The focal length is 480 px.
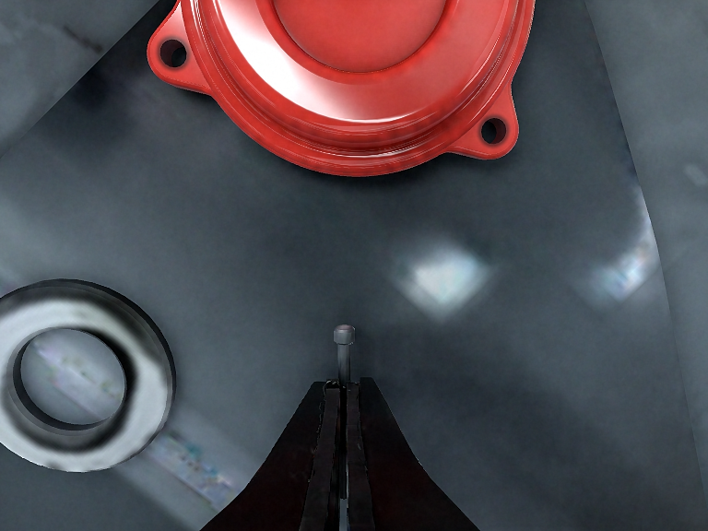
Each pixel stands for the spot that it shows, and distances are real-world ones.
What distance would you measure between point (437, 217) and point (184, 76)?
0.05 meters

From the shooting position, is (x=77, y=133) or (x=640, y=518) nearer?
(x=77, y=133)

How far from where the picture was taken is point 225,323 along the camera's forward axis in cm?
10.2

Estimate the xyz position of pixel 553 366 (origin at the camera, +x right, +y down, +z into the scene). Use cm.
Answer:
(4.4, 2.2, 10.6)

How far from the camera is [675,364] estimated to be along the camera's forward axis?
4.20 inches

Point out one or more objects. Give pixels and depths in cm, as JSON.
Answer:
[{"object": "metal washer ring", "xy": [123, 331], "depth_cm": 9.8}]

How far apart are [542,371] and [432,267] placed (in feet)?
0.11

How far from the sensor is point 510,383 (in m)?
0.11

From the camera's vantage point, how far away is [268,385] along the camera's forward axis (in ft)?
0.34

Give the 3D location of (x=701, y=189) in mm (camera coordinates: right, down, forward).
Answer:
(79, -17, 109)

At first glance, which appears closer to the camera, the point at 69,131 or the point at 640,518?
the point at 69,131

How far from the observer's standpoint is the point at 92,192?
0.10m

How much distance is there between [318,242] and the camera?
9.9 cm

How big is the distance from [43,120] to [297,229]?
5.3 cm

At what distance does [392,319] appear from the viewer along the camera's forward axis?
103 millimetres

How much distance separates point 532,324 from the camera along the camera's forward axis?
104 mm
